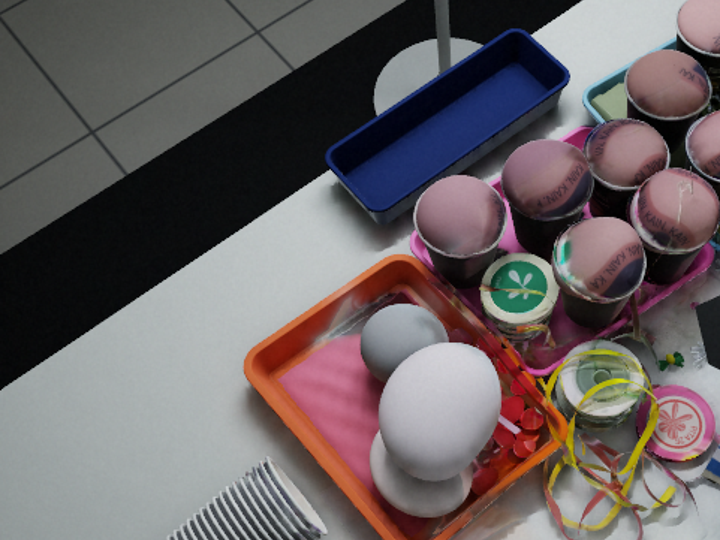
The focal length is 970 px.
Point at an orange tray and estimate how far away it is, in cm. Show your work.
Position in the image: (309, 334)
Edges: (322, 300), (492, 501)
Size in pixels = √((492 - 322)² + (501 - 300)²) = 263 px
Physical size ≈ 23.5 cm
Depth = focal length · physical size / size in pixels = 970 · 23.5 / 263 = 86.7 cm
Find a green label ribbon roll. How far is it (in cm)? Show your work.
Position in the image: (509, 280)
Edges: (515, 342), (522, 252)
Size in pixels = √((522 - 515)² + (342 - 252)²) = 90 px
Physical size ≈ 8.1 cm
Depth = focal length · physical size / size in pixels = 970 · 8.1 / 90 = 87.3 cm
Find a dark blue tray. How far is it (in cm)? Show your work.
Position in the image: (400, 135)
Edges: (348, 192), (549, 52)
Size in pixels = √((549 - 348)² + (192 - 52)²) = 245 px
Physical size ≈ 24.6 cm
Depth = focal length · physical size / size in pixels = 970 · 24.6 / 245 = 97.4 cm
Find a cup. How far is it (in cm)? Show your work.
Position in the image: (454, 219)
Edges: (426, 248), (505, 210)
Size in pixels = √((505 - 426)² + (248 - 210)²) = 88 px
Physical size ≈ 7.5 cm
Depth = focal length · physical size / size in pixels = 970 · 7.5 / 88 = 82.7 cm
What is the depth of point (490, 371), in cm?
77.2
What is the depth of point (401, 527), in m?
0.804
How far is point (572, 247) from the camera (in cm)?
80.0
